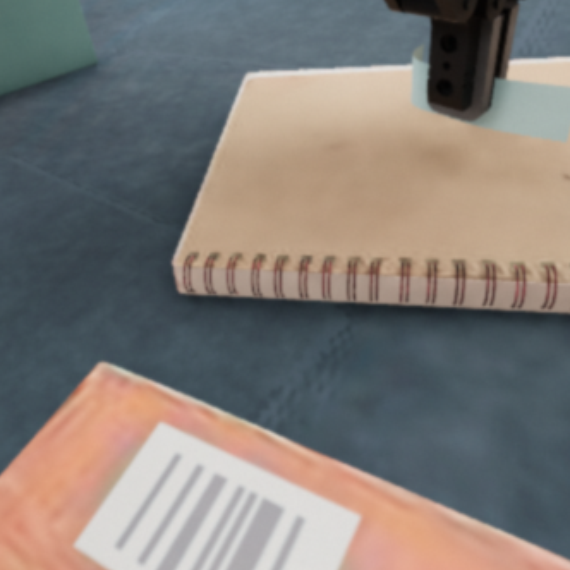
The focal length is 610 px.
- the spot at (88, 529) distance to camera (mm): 111
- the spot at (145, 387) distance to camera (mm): 134
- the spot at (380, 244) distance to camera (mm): 219
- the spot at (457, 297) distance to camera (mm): 210
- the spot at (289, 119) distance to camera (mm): 288
